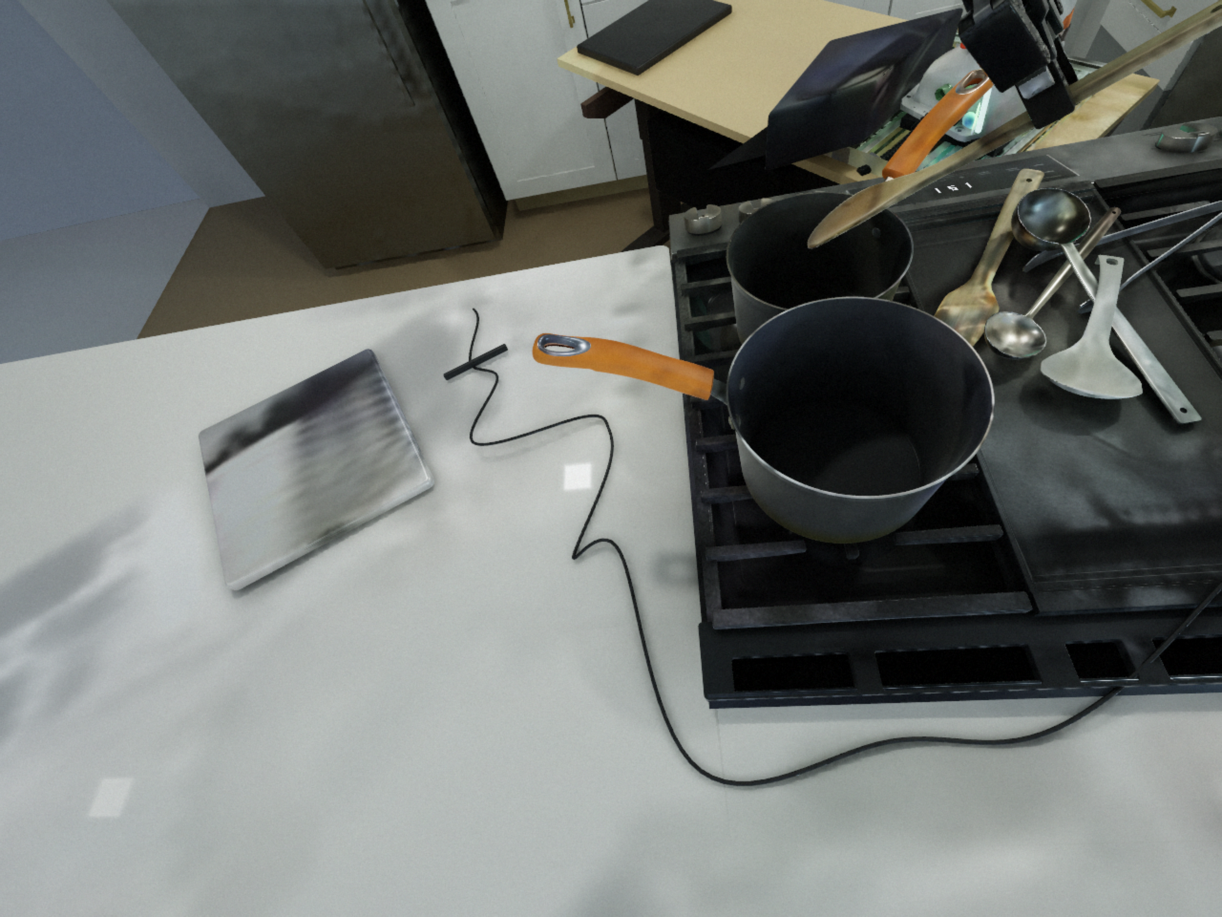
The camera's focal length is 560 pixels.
* **far object the stovetop grate at (782, 613) vs the closed laptop at (314, 439):** the closed laptop
* **breadth of the closed laptop at (314, 439):** 10 inches
